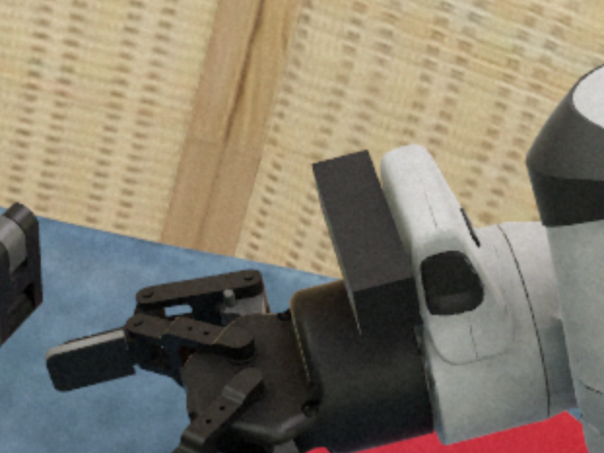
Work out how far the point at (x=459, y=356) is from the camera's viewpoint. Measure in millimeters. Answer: 732
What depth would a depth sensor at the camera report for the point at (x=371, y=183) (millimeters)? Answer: 747
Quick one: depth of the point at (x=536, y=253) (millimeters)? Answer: 749
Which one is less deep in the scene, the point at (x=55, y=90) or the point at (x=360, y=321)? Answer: point at (x=360, y=321)
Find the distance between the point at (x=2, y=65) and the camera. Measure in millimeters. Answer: 1347
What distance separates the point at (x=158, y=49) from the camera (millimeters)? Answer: 1335
